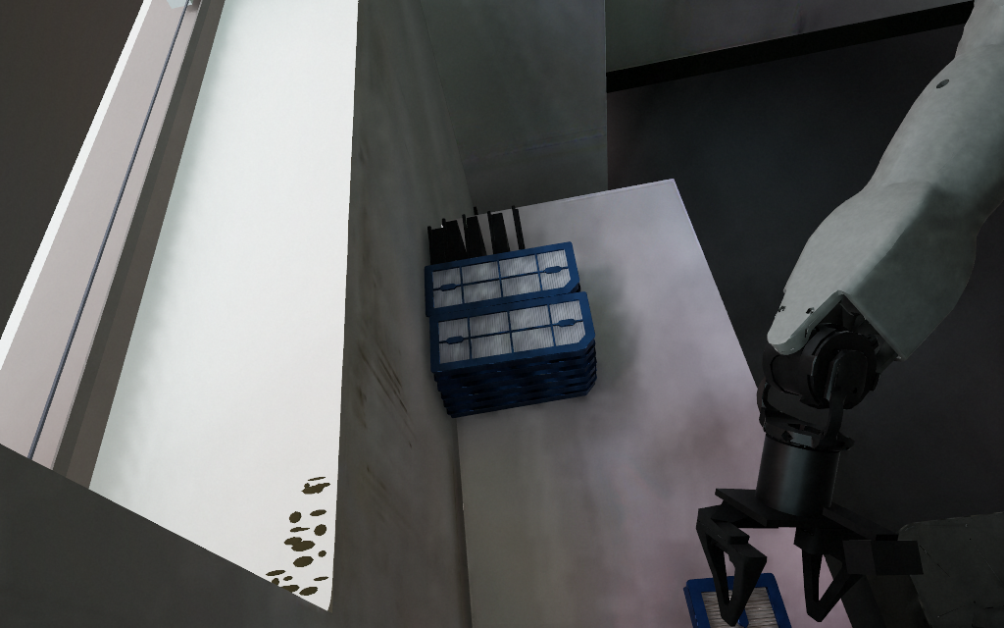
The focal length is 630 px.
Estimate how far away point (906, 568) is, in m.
0.435
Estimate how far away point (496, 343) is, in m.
0.795
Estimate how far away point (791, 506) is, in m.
0.504
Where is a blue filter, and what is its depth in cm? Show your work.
Pixel: (530, 331)
Opposite edges: (430, 347), (593, 321)
Apparent size = sqrt((593 - 430)**2 + (347 - 321)**2) = 165 px
Actual size ~ 20.6 cm
Distance from the camera = focal length * actual size / apparent size = 630 * 20.6 / 165 = 78.7 cm
